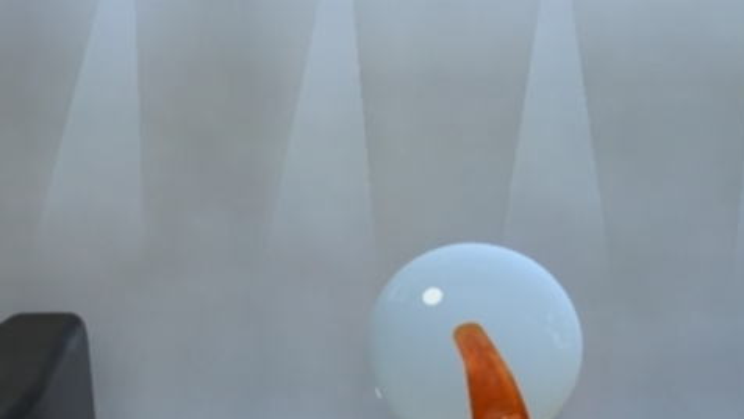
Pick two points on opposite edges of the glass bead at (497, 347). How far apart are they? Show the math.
Physical size ~ 1.8 cm
Edge pixels: (365, 347), (583, 347)
Apparent size = 583 - 365 = 218 px
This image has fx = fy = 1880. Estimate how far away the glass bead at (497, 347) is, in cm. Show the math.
Distance = focal length * physical size / apparent size = 1880 * 1.8 / 218 = 15.5 cm
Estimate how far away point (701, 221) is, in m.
0.17
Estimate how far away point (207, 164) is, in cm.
16.7
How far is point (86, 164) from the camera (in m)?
0.17
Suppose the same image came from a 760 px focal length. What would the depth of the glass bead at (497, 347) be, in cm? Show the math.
Distance = focal length * physical size / apparent size = 760 * 1.8 / 218 = 6.3 cm
